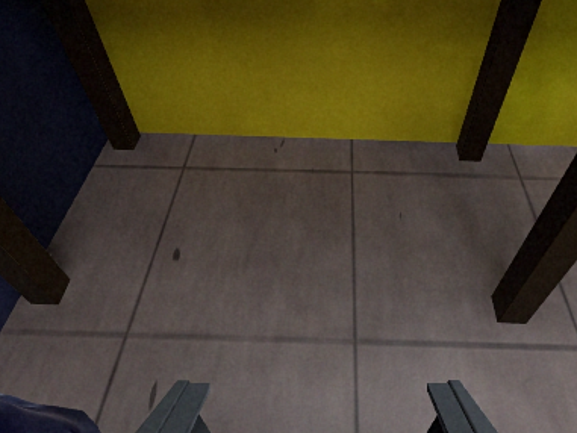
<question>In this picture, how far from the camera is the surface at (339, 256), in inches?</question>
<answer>39.3 inches</answer>
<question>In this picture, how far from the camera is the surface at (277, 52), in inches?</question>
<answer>40.5 inches</answer>
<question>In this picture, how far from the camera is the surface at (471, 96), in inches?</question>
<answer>40.9 inches</answer>
